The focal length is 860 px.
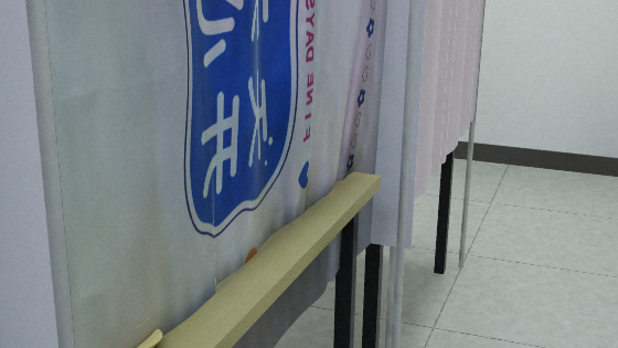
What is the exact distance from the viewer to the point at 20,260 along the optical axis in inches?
23.66

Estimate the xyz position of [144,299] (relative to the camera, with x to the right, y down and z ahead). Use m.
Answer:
(-0.192, 0.146, 0.990)

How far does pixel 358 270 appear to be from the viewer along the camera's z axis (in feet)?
9.865

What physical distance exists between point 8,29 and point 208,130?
0.533 meters

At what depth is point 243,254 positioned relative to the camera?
1239mm

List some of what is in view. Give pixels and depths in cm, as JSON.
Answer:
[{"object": "utensil", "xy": [153, 337], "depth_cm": 101.1}]

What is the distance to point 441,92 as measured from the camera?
88.93 inches

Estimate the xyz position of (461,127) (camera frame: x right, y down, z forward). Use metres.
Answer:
(0.476, -0.144, 2.669)

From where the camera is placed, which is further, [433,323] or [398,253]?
[433,323]

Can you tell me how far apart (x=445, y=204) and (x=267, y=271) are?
5.768 feet

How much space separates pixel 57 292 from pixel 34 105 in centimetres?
15.1

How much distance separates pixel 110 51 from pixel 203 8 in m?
0.194

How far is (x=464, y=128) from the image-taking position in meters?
2.685

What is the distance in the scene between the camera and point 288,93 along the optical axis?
1327 millimetres

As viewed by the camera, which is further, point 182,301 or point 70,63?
point 182,301

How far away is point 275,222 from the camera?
1.365 meters

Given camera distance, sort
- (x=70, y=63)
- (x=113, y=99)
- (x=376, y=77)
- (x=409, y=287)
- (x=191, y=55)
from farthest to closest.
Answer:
(x=409, y=287)
(x=376, y=77)
(x=191, y=55)
(x=113, y=99)
(x=70, y=63)

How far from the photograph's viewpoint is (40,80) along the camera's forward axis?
58.2 cm
